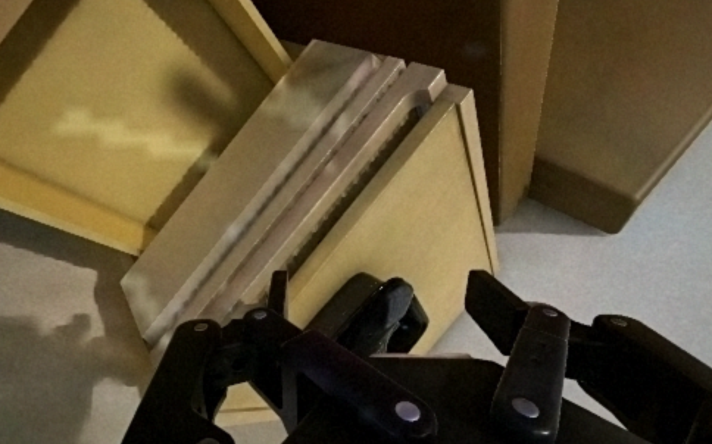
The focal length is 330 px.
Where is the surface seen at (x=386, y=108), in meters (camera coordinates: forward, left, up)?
(0.313, -0.024, 0.104)

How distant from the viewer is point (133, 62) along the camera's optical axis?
379 millimetres

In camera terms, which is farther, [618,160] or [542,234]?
[542,234]

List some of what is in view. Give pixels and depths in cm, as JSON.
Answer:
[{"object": "drawer", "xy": [269, 158], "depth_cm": 34.7}]

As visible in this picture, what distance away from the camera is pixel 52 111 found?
34.2cm

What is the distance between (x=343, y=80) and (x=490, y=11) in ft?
0.522

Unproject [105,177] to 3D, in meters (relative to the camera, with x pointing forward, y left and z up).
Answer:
(0.410, 0.348, 0.062)

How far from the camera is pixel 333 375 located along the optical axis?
0.245 ft

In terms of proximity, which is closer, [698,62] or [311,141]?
[311,141]

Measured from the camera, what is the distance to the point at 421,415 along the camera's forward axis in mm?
66

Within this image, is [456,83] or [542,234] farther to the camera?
[542,234]

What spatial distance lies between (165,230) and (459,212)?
373 mm

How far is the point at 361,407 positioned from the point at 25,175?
48.9 centimetres

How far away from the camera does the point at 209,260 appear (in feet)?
1.065

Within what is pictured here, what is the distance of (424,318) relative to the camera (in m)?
0.434

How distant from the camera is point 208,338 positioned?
0.091 metres

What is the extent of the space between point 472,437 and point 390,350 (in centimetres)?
42.2

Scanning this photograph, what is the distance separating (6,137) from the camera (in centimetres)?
32.3
